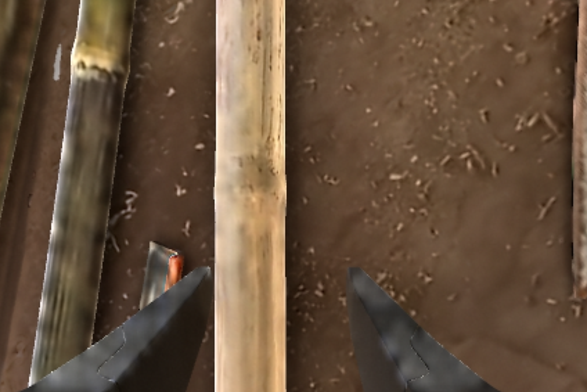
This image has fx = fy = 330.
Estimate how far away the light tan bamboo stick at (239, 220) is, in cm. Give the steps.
True span ~ 3.2 cm
Endpoints: (215, 220), (284, 220)
Span in pixels = 284 - 215 = 69 px
Distance = focal length * true span / span in pixels = 330 * 3.2 / 69 = 15.3 cm
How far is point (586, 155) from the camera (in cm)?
15.1
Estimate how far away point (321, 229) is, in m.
0.177
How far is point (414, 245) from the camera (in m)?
0.168
